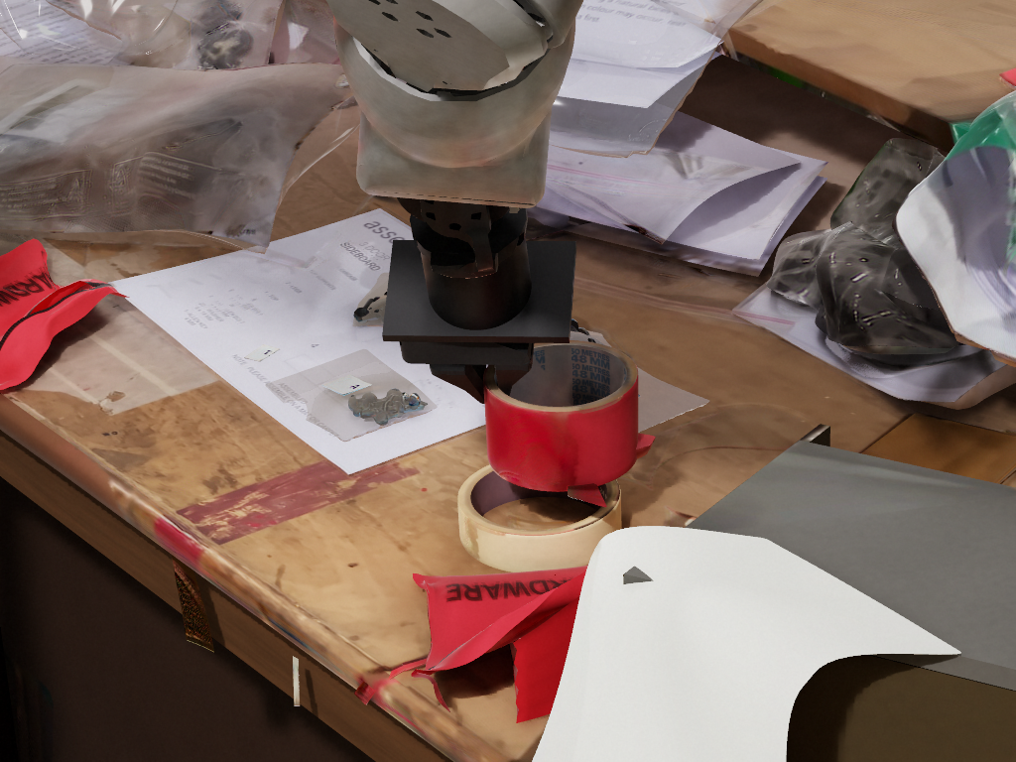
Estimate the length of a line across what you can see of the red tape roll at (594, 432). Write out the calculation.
Real size ≈ 8.6 cm
Edges: (486, 429), (637, 420)
Apparent size = √((637 − 486)² + (429 − 420)²) = 151 px
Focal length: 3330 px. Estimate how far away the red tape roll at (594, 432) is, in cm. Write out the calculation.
Distance from the camera = focal length × real size / apparent size = 3330 × 8.6 / 151 = 189.7 cm
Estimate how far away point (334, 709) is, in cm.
190.2
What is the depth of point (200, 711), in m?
2.263
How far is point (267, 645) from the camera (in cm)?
194.6
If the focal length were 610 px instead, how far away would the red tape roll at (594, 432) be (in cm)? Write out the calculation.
Distance from the camera = focal length × real size / apparent size = 610 × 8.6 / 151 = 34.7 cm
